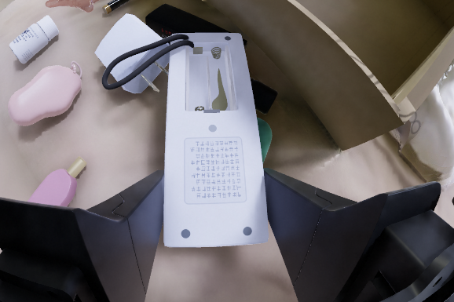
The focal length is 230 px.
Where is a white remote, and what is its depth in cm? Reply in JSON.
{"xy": [218, 124], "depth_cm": 10.9}
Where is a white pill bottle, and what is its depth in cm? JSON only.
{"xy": [36, 41], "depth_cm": 16.5}
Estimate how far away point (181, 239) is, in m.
0.09
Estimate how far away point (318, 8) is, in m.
0.16
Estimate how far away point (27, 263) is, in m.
0.04
